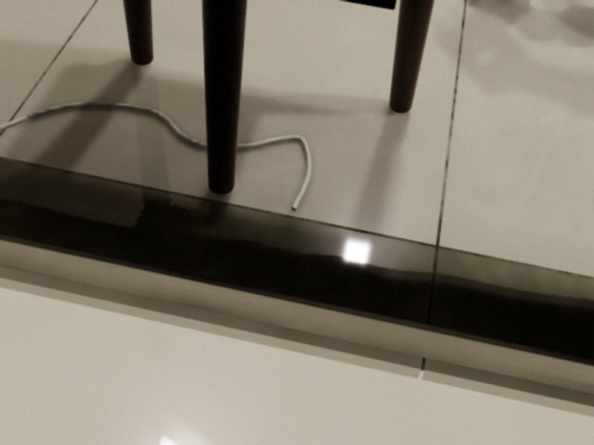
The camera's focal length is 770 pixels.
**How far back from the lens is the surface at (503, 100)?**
118.0 cm

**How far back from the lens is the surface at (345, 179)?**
104.2 cm

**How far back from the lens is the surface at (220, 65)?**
85.7 cm

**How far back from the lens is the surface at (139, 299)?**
88.7 cm

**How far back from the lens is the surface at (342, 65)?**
121.1 cm

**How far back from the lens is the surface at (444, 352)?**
84.7 cm

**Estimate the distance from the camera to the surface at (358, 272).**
93.7 cm

